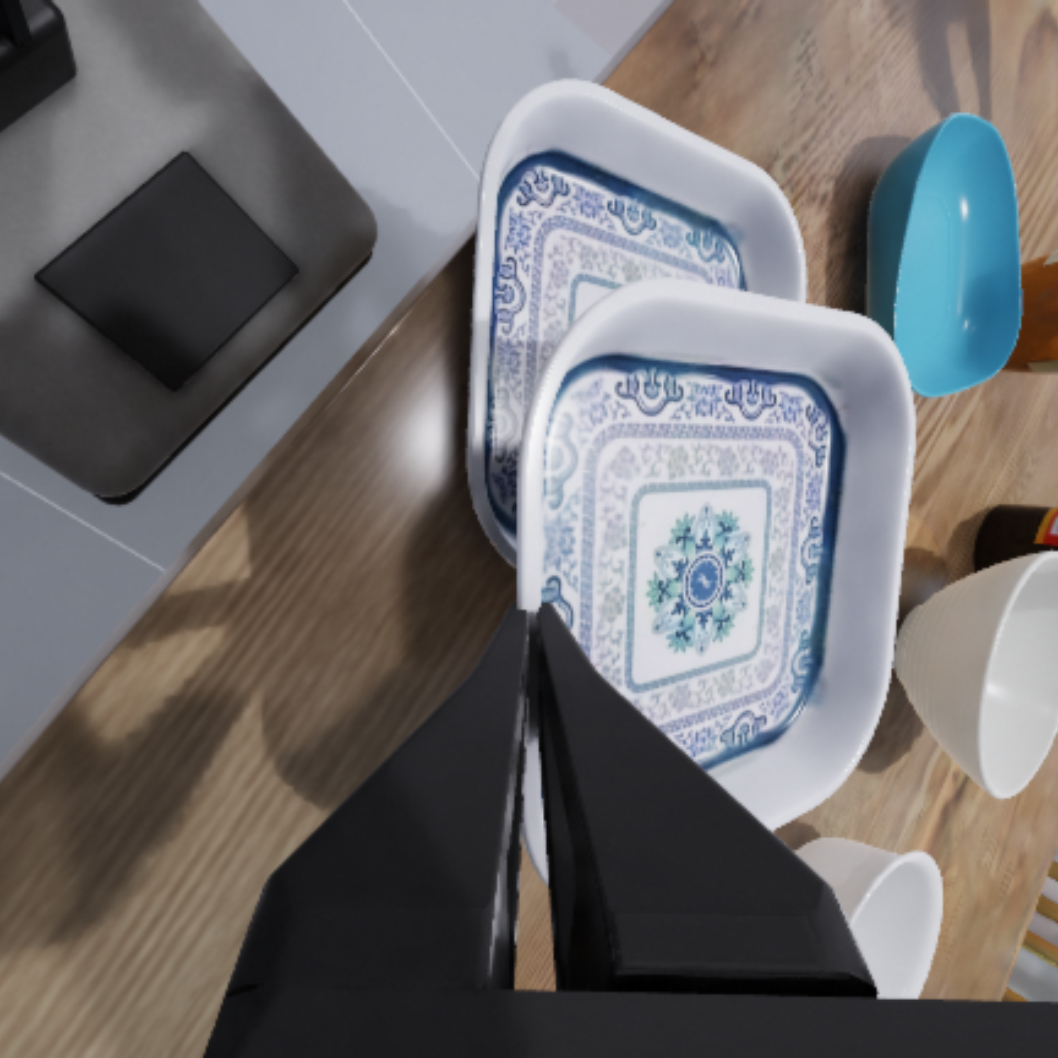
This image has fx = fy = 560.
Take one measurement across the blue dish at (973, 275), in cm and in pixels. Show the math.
Real size: about 12.9 cm
Opposite edges: (944, 117), (944, 396)
Size in pixels = 396 - 117 = 279 px
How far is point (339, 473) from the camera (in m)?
0.164
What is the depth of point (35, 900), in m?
0.138
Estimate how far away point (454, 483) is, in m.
0.183
